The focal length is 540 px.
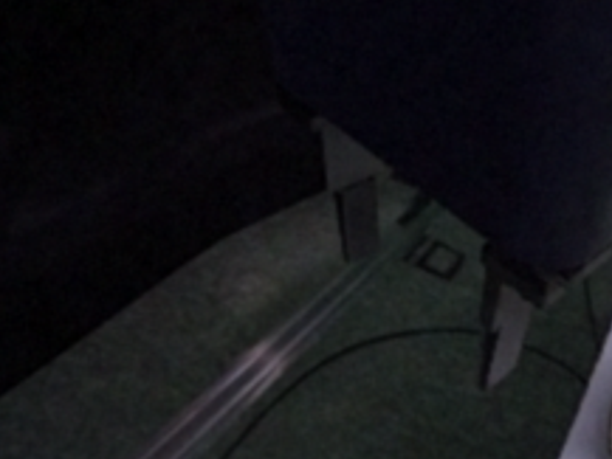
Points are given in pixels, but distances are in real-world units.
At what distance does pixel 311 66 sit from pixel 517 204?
3.86 inches

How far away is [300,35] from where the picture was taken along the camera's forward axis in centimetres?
19.4

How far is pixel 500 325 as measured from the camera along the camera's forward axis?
184 millimetres

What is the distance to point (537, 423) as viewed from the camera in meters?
0.986

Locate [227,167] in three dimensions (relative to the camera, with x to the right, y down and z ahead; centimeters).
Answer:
(-15.0, -14.8, 140.1)

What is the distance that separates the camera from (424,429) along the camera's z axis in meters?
1.024

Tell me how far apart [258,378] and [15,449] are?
37.7 centimetres

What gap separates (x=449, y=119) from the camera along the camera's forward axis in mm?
139

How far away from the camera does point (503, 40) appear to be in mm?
109

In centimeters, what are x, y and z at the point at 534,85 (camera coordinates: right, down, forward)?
(4.9, -3.1, 10.7)

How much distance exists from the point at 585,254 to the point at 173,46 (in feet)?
3.695

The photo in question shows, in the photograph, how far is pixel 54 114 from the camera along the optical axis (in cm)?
107.3

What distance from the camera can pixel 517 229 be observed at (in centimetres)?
13.5

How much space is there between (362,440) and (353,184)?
0.880m

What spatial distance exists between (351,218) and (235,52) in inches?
41.49

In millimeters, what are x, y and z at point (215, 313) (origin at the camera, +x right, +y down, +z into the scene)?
(-158, 179, 1311)

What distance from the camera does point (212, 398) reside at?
1.128 meters

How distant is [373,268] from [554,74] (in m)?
1.239
